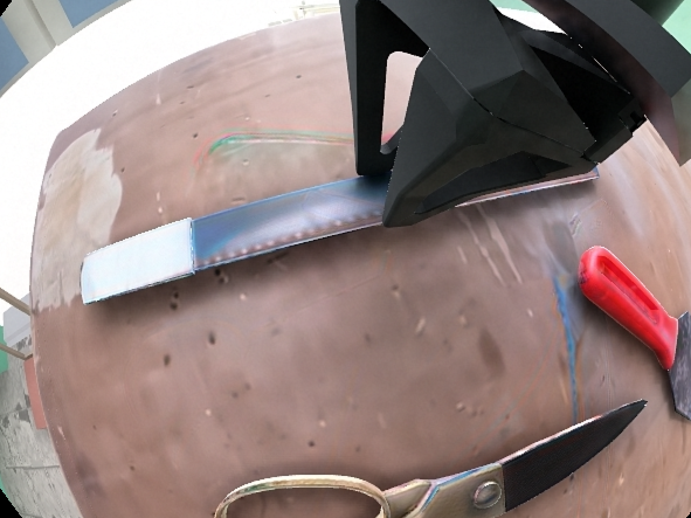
Along the optical axis, pixel (200,96) is offset behind the red handled scraper seen at (624,292) by 0.06m.
The segment joining the red handled scraper seen at (624,292) and the scissors seen at (516,482) has a length of 0.11m.
The Euclidean distance from the long flat blue strip seen at (260,232) to pixel (470,396) measures 0.11m.
The scissors seen at (516,482) sits 0.08m from the camera.
